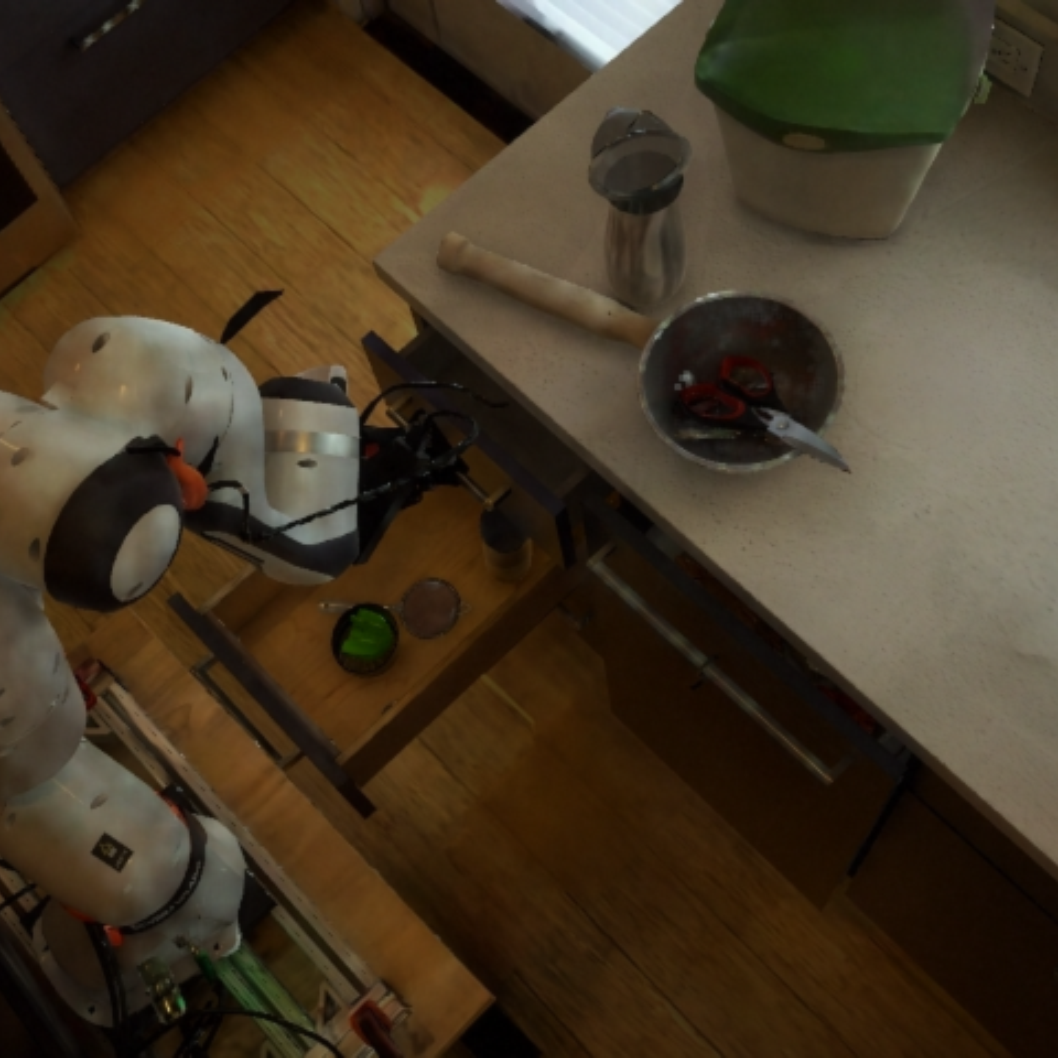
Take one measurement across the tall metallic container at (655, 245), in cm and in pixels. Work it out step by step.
Real size ≈ 8.4 cm
Edge pixels: (603, 240), (687, 240)
Size in the image = 687 - 603 = 84 px
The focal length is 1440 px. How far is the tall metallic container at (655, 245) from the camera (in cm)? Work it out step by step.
Distance from the camera = focal length · real size / size in the image = 1440 · 8.4 / 84 = 144.0 cm
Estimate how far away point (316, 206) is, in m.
2.77
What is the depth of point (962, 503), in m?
1.39
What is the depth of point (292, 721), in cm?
159.4
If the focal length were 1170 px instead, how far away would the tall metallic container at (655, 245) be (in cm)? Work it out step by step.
Distance from the camera = focal length · real size / size in the image = 1170 · 8.4 / 84 = 117.0 cm
